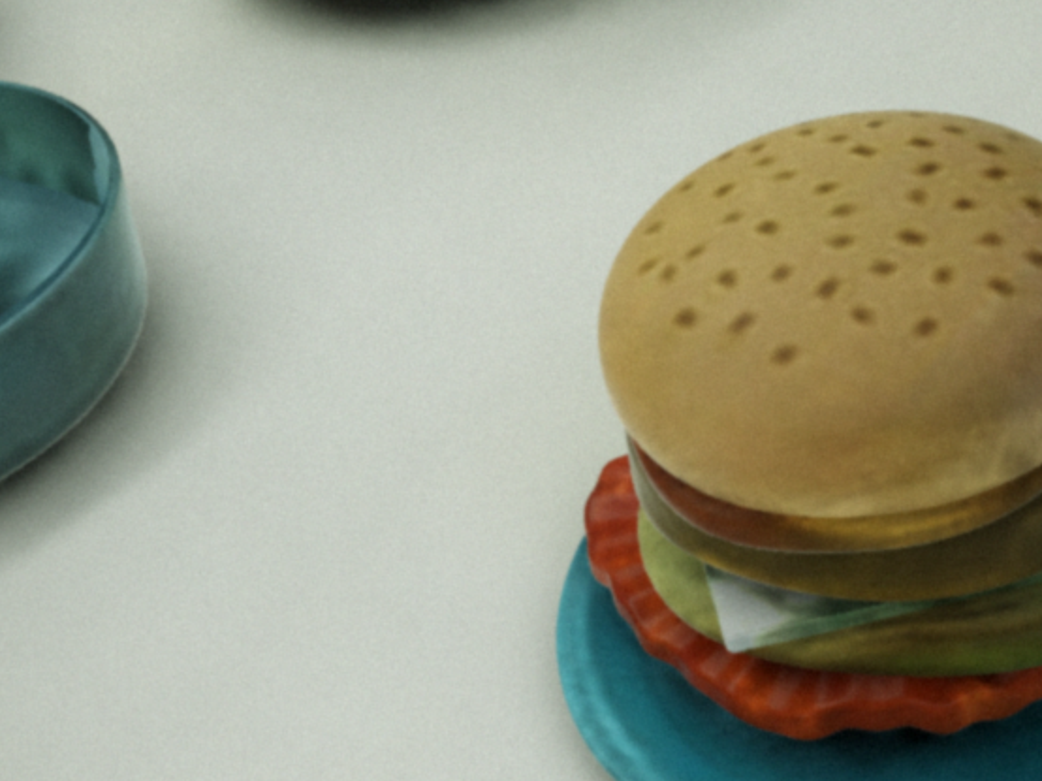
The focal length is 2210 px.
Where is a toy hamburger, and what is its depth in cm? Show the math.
Location: (837, 294)
Endpoints: (884, 111), (884, 730)
Size in pixels = 730 - 111 = 619 px
True size ≈ 7.7 cm
Distance from the camera = focal length * true size / size in pixels = 2210 * 7.7 / 619 = 27.5 cm
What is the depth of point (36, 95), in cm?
40.2
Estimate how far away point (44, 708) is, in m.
0.31
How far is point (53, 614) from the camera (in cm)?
32.8
